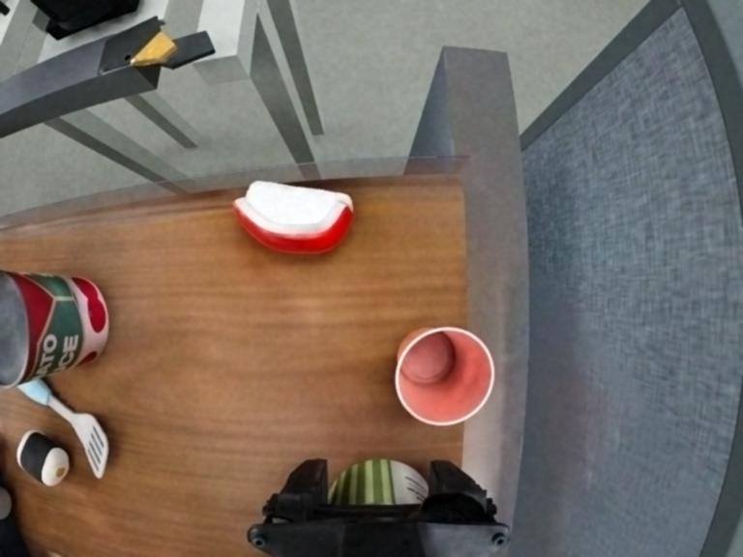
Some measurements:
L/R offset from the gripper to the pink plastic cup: Right by 1.1 inches
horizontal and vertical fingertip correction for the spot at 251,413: Left by 2.9 inches, up by 1.2 inches
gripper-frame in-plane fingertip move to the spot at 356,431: Left by 0.5 inches, up by 0.8 inches
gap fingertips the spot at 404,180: 6.5 inches
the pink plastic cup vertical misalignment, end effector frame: Up by 2.5 inches
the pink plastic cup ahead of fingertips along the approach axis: 0.6 inches
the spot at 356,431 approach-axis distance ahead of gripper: 0.8 inches
